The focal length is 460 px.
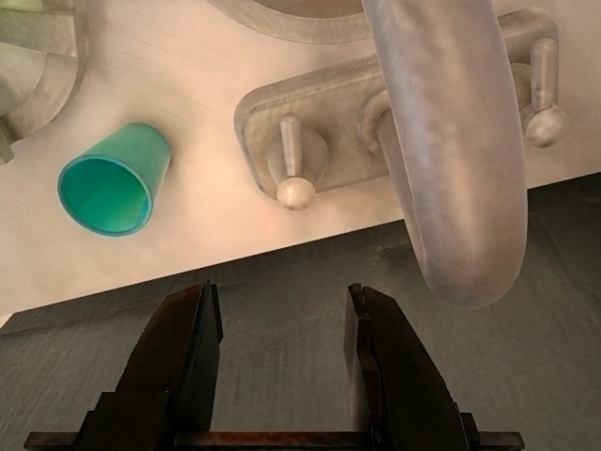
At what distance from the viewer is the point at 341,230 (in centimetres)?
27.1

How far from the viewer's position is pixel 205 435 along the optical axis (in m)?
0.092

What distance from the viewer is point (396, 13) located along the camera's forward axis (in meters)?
0.070

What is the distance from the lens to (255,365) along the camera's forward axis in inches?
11.10

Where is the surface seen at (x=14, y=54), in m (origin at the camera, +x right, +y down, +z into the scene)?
(-0.135, -0.080, 0.218)

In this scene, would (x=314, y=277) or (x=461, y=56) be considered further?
(x=314, y=277)

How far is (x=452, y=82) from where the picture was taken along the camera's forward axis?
0.067 m

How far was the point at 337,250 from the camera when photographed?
367 millimetres

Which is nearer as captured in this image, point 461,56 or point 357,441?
point 461,56

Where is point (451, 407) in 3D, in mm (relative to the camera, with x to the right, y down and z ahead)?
(29, 35, 89)

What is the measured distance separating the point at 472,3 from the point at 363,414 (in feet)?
0.253

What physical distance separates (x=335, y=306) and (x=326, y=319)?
1.3cm

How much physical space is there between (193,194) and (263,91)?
7.3 cm

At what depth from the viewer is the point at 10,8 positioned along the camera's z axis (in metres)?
0.187

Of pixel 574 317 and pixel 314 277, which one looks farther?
pixel 314 277

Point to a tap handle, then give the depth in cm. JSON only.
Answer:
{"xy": [286, 163], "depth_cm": 18.8}

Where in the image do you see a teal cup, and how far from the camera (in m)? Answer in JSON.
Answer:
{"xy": [113, 190], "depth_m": 0.230}

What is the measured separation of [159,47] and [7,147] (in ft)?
0.294

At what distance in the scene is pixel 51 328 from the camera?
0.390m

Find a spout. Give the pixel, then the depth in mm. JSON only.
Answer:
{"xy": [445, 155], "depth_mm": 70}
